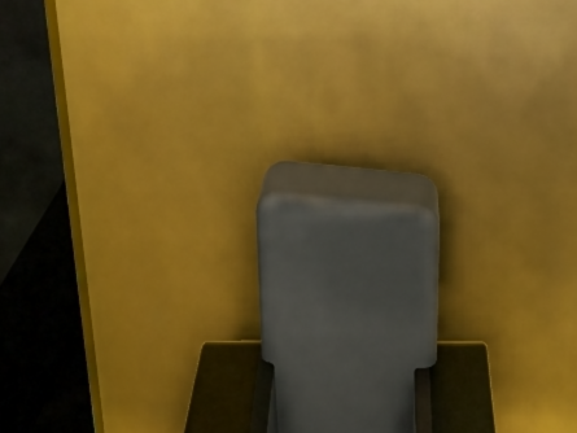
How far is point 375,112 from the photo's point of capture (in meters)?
0.108

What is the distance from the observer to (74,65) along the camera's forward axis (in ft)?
0.357

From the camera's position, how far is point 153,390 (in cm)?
12.5

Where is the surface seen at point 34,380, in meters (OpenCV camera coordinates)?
(-0.109, 0.070, 0.534)

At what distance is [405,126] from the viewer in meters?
0.109

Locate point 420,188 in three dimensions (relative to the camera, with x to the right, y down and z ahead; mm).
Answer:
(11, -2, 102)

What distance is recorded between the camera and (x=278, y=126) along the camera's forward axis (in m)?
0.110

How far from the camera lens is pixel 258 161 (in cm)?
11.2

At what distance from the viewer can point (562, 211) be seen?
11.1 cm

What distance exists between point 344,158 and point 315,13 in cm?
1.4

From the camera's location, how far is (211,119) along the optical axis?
4.33 inches

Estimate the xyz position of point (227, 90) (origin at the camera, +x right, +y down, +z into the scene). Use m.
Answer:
(-0.005, -0.011, 0.109)

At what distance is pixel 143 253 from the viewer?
0.117 meters

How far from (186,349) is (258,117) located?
2.7cm
